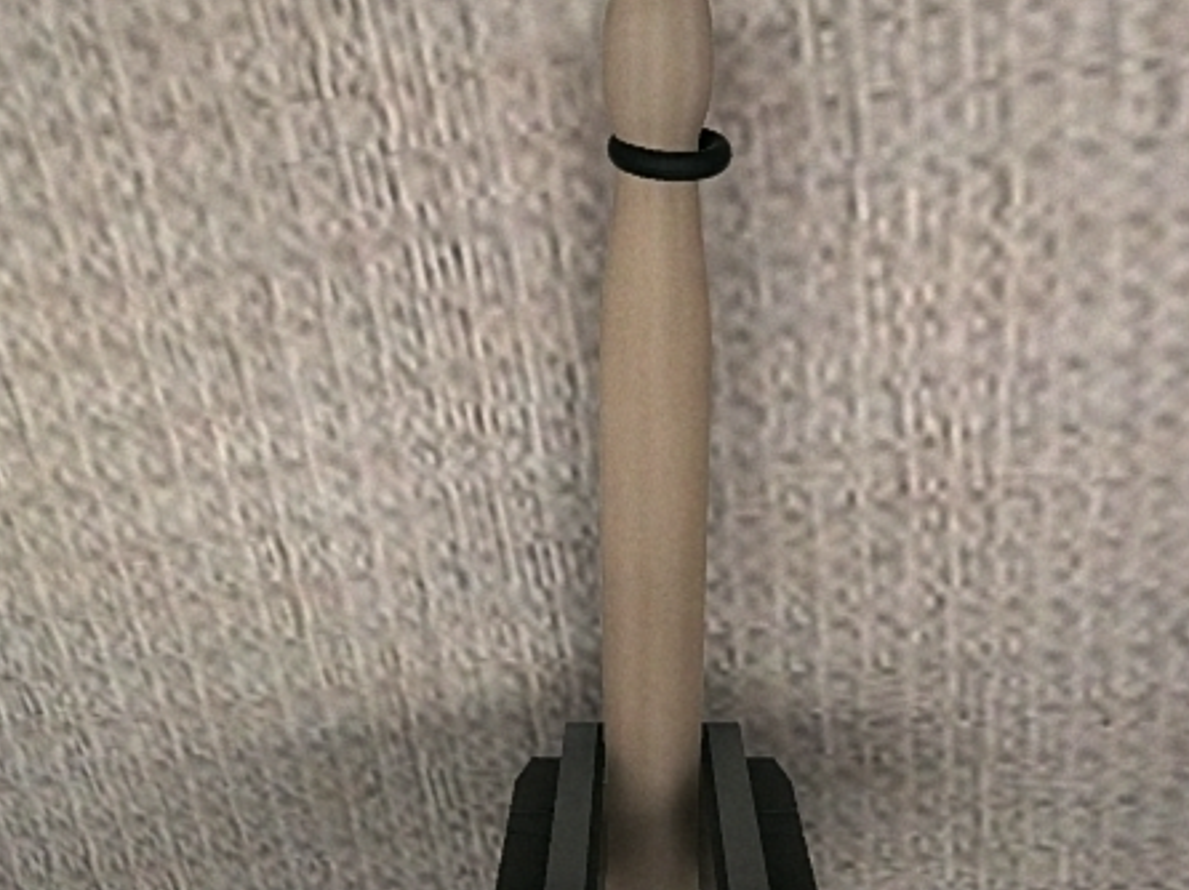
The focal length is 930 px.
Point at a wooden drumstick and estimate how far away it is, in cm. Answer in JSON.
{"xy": [675, 73], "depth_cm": 10.5}
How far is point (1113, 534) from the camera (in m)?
0.162
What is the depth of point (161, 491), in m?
0.159
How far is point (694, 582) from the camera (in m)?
0.128
